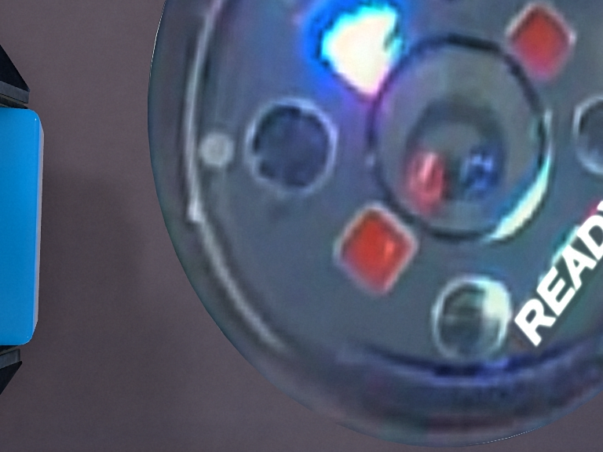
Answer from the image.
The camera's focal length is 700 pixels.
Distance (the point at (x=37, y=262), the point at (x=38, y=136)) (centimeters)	3
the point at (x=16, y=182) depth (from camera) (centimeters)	15
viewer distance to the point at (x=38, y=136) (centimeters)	15
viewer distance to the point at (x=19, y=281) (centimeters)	15
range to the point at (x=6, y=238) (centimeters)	15
